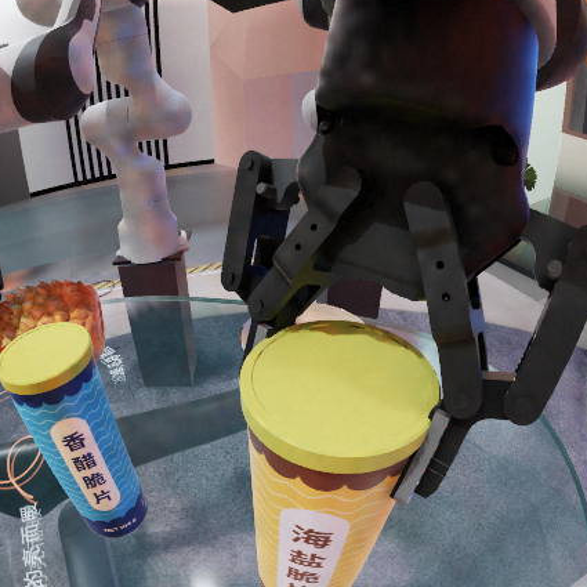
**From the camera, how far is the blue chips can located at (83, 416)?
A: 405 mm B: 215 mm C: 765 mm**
B

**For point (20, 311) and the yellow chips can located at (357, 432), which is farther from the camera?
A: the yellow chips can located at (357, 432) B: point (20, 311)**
B

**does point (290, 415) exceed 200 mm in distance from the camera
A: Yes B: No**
B

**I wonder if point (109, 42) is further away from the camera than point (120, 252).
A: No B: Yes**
A

